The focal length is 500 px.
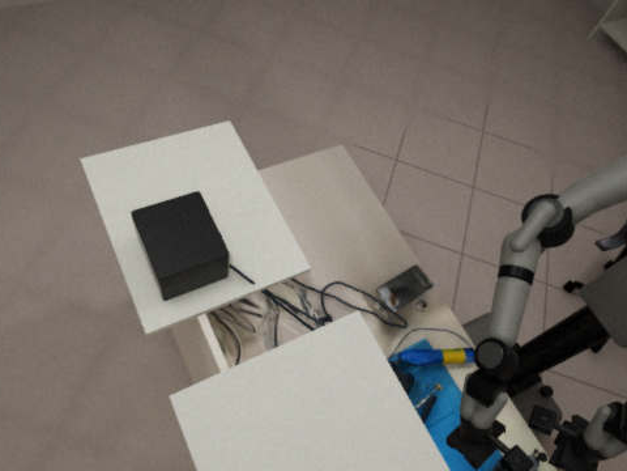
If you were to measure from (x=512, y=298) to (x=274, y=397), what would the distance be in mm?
460

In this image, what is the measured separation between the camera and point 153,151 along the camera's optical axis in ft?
3.618

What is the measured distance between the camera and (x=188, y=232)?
0.907 meters

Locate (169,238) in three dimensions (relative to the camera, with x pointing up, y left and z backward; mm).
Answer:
(-6, 256, -894)

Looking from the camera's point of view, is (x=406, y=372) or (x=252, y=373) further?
(x=406, y=372)

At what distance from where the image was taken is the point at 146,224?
0.902m

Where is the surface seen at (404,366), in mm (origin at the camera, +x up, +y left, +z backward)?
(-310, -214, -1181)

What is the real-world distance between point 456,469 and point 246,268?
0.631m

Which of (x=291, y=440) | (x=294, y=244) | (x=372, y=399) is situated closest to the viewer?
(x=291, y=440)

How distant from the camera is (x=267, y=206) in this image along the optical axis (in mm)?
1077

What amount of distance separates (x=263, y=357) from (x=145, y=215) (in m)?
0.333

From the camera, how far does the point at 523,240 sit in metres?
0.915

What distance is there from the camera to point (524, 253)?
3.024 feet

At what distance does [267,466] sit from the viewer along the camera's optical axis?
2.688ft

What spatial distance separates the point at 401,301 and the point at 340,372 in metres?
0.394

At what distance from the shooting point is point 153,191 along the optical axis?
105.0 cm

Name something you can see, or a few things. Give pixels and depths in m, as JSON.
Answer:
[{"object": "dark grey phone", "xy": [412, 288], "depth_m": 1.285}, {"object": "black box", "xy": [200, 251], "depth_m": 0.891}]
